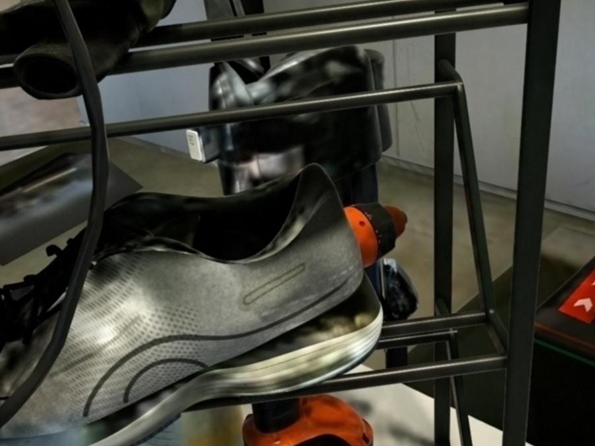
Estimate the real-world distance between the black rack near (x=528, y=8) and point (x=182, y=57). (in inches) A rough figure will do.

about 6 inches

Depth to the black rack near (x=528, y=8), please. (in inches) A rough figure will do.

about 14 inches

Which is further off, point (x=182, y=57) or point (x=384, y=125)?

point (x=384, y=125)

